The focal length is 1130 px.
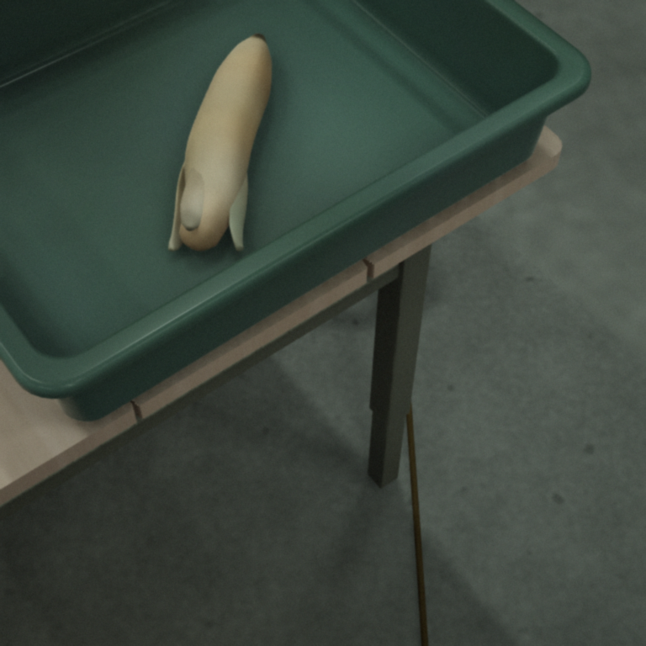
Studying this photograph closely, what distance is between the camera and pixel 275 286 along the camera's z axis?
1.853 feet

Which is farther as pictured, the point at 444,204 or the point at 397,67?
the point at 397,67

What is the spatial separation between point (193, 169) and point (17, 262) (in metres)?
0.107

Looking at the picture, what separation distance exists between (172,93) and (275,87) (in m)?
0.062

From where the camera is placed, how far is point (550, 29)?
618mm

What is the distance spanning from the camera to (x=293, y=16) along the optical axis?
2.373ft

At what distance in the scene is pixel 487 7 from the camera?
634mm

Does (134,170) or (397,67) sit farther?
(397,67)

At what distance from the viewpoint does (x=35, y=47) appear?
2.265 feet

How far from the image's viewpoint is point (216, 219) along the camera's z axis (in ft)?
1.970

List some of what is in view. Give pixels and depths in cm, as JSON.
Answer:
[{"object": "half peeled banana", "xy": [225, 119], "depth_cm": 62.5}]

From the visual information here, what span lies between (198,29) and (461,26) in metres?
0.169

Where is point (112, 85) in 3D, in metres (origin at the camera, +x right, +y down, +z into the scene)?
(-0.128, -0.144, 0.687)

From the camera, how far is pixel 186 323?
1.667 feet

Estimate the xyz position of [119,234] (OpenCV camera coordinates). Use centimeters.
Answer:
(-11.2, -4.9, 62.0)

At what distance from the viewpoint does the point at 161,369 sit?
1.810 ft

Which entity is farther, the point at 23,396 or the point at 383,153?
the point at 383,153

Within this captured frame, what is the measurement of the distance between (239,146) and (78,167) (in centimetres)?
9.8
